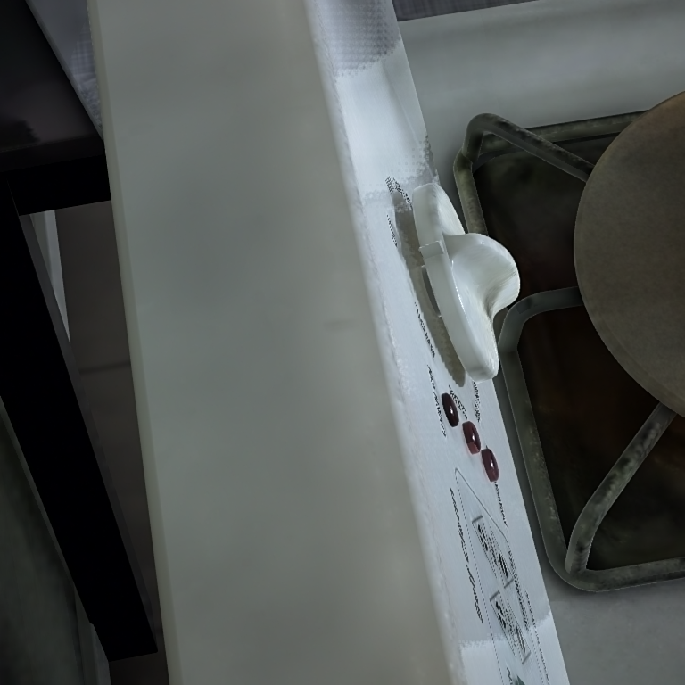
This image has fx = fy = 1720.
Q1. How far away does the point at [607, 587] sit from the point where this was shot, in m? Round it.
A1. 0.64

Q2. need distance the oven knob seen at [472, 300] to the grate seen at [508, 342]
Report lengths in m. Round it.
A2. 0.24

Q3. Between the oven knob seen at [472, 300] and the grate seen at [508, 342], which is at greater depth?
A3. grate

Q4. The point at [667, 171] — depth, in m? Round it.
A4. 0.69

